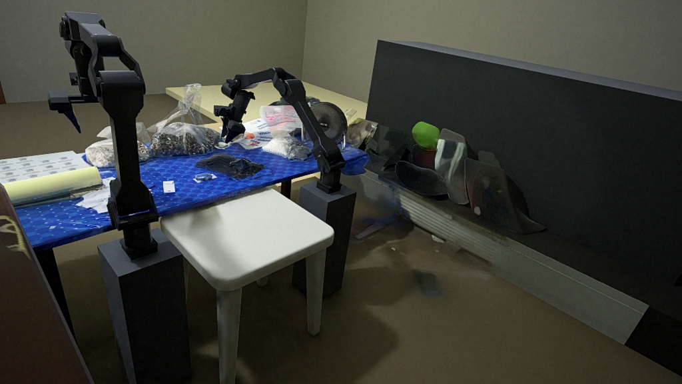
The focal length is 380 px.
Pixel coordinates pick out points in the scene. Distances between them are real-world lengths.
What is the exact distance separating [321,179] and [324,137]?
14.5 cm

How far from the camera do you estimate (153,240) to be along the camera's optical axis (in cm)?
89.2

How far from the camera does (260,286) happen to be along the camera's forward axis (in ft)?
4.804

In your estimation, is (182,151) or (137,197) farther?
(182,151)

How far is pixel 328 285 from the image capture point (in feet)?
4.680

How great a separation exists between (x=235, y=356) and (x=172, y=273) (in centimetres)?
30.4

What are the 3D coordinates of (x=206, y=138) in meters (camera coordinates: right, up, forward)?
(-0.518, 0.207, 1.454)

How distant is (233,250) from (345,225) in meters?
0.477

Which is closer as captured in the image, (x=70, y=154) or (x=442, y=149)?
(x=70, y=154)

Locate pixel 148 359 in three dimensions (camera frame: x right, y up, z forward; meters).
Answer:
(-0.486, -0.424, 0.953)

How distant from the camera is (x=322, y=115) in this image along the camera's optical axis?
1.582 meters

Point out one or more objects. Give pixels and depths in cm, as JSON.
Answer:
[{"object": "black curved container", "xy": [423, 178], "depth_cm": 191.8}, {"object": "glossy grey packet", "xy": [457, 144], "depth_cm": 183.6}, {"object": "dark pointed slab", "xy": [504, 203], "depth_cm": 168.6}, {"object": "rolled sticker sheet", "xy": [30, 179], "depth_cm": 100.3}]

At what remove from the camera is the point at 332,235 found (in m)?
1.102

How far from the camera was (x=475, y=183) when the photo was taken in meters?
1.748

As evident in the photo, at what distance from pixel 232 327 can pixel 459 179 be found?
1.278 m

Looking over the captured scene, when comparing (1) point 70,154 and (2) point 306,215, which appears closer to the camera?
(2) point 306,215

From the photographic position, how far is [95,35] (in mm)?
699

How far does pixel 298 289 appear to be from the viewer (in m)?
1.472
